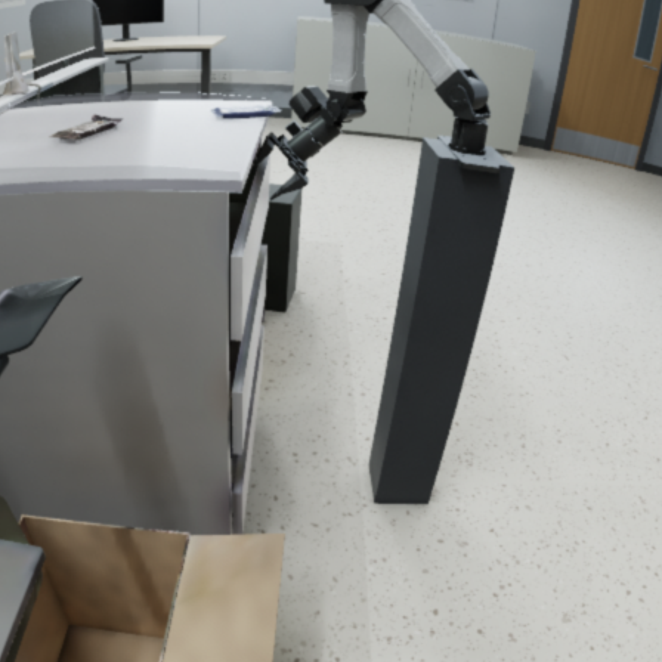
Depth comparison of the spot at pixel column 145, row 124 and the spot at pixel column 110, row 534: the farther is the spot at pixel column 145, row 124.
The image puts the spot at pixel column 256, row 200 at a depth of forty-three inches.
In camera coordinates, the spot at pixel column 83, row 404 has a depth of thirty-nine inches.
From the camera's viewpoint, the closer of the spot at pixel column 591, row 460 and the spot at pixel column 138, row 339 is the spot at pixel column 138, row 339.
The estimated depth of the spot at pixel column 248, row 562 from the camera is thirty-three inches.
